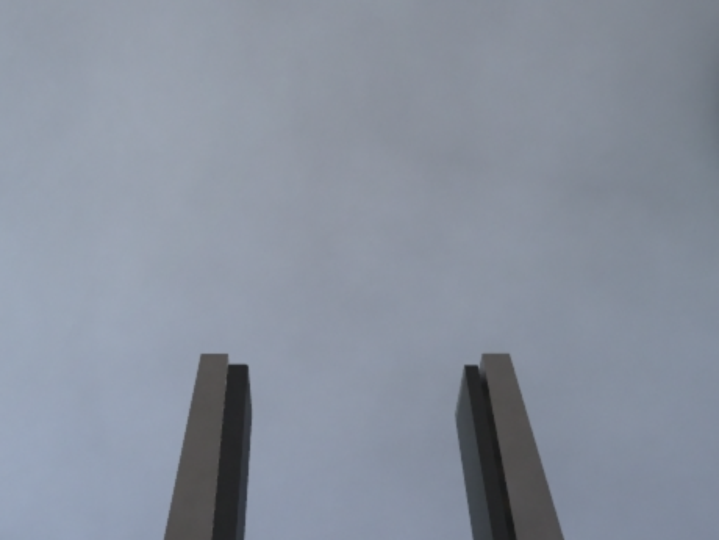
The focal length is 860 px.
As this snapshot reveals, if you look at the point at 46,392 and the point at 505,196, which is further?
the point at 46,392

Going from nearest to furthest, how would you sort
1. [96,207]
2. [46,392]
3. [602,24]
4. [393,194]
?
1. [602,24]
2. [393,194]
3. [96,207]
4. [46,392]

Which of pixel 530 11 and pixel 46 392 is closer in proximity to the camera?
pixel 530 11

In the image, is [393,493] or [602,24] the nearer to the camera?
[602,24]

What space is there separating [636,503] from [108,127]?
19.7 cm

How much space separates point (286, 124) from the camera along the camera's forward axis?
25.3cm

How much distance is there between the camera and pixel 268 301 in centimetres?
26.8

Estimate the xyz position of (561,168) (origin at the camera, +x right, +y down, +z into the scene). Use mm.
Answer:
(55, -28, 241)

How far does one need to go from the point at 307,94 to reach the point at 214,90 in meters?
0.028

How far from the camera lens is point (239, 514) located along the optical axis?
4.37 inches

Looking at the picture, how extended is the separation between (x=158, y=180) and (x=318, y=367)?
7.7cm

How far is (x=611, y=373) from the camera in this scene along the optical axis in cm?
25.2

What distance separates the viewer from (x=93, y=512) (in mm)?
303

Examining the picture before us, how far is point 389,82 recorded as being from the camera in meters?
0.244

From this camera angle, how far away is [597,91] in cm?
23.4

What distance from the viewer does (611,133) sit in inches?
9.29

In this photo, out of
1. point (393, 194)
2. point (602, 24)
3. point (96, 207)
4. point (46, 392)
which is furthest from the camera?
point (46, 392)

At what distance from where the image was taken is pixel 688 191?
236 mm

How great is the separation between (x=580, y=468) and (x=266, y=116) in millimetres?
141

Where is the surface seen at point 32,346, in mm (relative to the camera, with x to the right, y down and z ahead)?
(-113, 26, 291)

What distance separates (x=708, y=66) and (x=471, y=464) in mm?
151

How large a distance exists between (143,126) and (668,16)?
0.151 meters

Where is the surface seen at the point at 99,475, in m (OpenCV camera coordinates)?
(-0.092, 0.073, 0.298)
